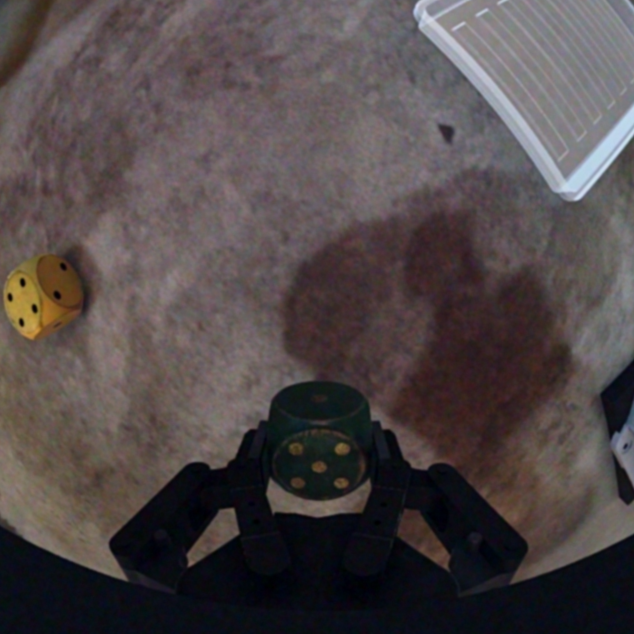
The yellow die seen at (41, 287) vs the green die seen at (305, 463), which is nearer the lens? Tell me briefly.

The green die is nearer.

What is the distance between the camera and the shallow rectangular container seen at (606, 62)? Answer in a sentence.

The camera is 17.0 centimetres from the shallow rectangular container seen at (606, 62).

So how far away from us is the point at (388, 389) in this picture? Tell me briefly.

Roughly 24.3 centimetres from the viewpoint.

Estimate the distance from the camera to the point at (271, 428). Tell me briefly.

The point at (271, 428) sits about 15.6 centimetres away.

Let me know how far beyond the point at (257, 547) the point at (365, 173) sits along the viewing direction. Tell me briefly.

12.5 centimetres more distance.

camera distance: the point at (95, 240) less than the point at (217, 587)? (Y/N)

N

Range to the point at (193, 116)? Tell me briefly.

Looks like 20.1 centimetres.

